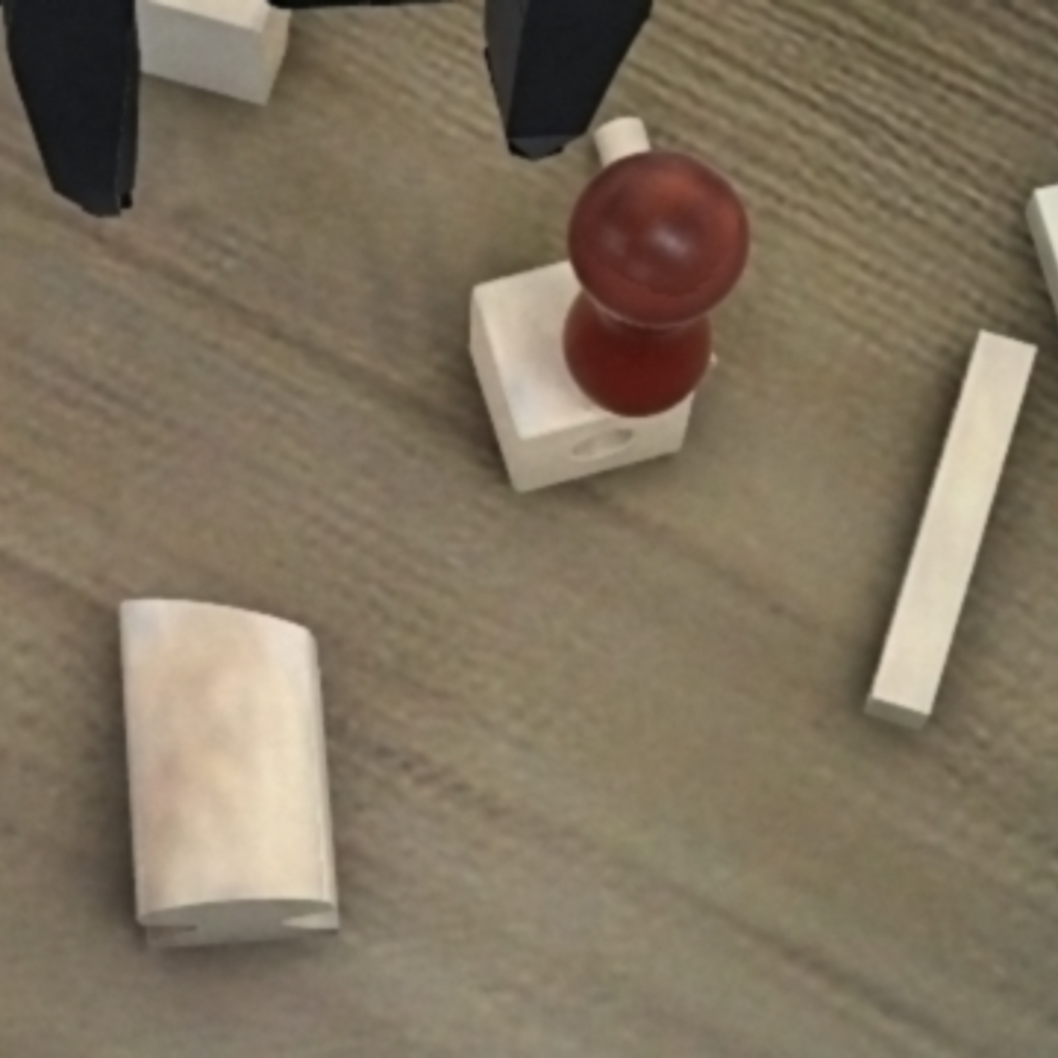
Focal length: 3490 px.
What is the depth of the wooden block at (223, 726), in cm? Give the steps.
Real span ≈ 5.6 cm
Opposite edges: (215, 605), (239, 943)
Apparent span = sqrt((239 - 215)^2 + (943 - 605)^2) = 339 px
Distance = focal length * real span / apparent span = 3490 * 5.6 / 339 = 57.7 cm
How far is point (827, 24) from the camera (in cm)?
62.8
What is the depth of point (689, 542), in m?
0.60
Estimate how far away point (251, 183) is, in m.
0.62
